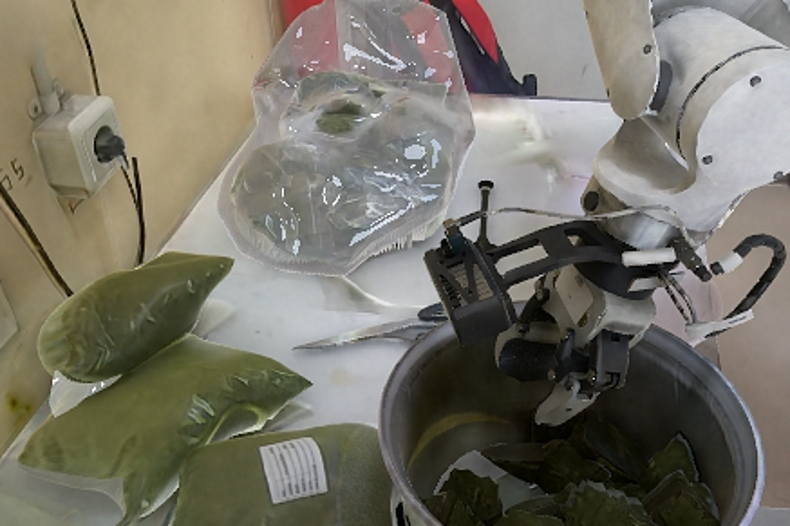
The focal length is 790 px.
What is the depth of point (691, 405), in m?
0.557
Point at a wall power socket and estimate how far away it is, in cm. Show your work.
Position in the image: (98, 147)
Edges: (66, 103), (98, 189)
Span in pixels = √((98 − 66)² + (189 − 103)²) = 92 px
True span ≈ 9.4 cm
Depth = focal length × true span ÷ span in pixels = 790 × 9.4 ÷ 92 = 80.7 cm
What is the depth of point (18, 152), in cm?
74.4
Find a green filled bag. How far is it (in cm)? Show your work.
Position in the image: (103, 329)
Edges: (45, 369), (221, 256)
Span in pixels = √((221 − 45)² + (369 − 256)²) = 209 px
True span ≈ 19.0 cm
Depth = focal length × true span ÷ span in pixels = 790 × 19.0 ÷ 209 = 71.8 cm
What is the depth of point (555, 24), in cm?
225.9
